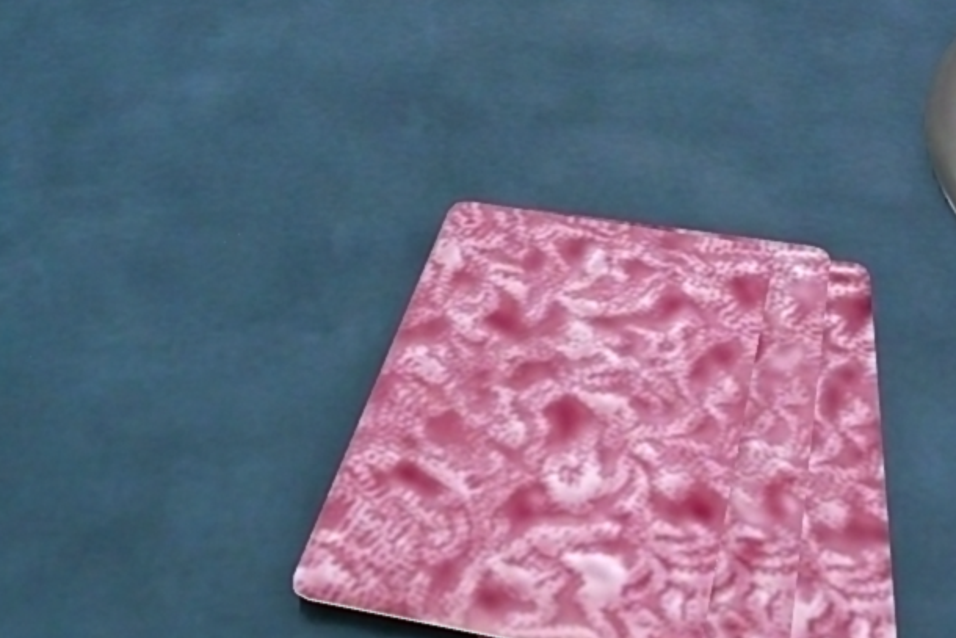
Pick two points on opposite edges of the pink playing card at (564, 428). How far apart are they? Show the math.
Actual size: about 5.7 cm
Edges: (371, 390), (734, 463)
Size in the image = sqrt((734 - 371)^2 + (463 - 390)^2) = 370 px
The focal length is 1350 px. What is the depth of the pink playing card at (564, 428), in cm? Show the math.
Depth = focal length * actual size / size in the image = 1350 * 5.7 / 370 = 20.8 cm
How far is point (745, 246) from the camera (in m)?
0.23
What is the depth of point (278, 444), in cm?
20.8
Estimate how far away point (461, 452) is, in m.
0.20
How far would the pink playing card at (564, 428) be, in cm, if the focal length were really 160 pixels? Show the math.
Depth = focal length * actual size / size in the image = 160 * 5.7 / 370 = 2.5 cm
